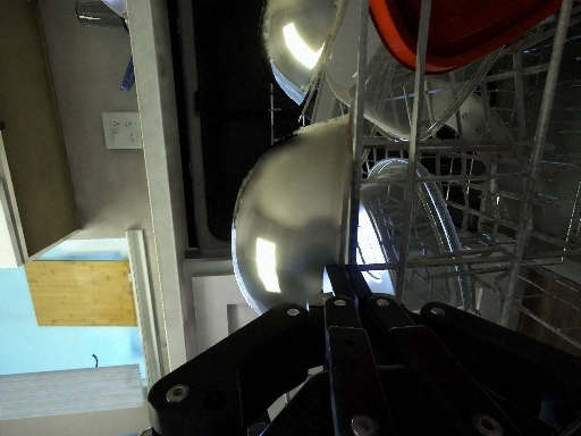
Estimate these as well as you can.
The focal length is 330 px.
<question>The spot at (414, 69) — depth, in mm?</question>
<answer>200</answer>
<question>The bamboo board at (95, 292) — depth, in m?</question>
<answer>1.346</answer>
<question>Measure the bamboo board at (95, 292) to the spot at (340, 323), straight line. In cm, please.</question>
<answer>150.7</answer>
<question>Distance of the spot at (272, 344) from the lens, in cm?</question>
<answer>10.4</answer>
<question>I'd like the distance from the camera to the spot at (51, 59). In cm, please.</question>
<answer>108.2</answer>
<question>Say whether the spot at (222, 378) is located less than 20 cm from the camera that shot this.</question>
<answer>Yes.</answer>
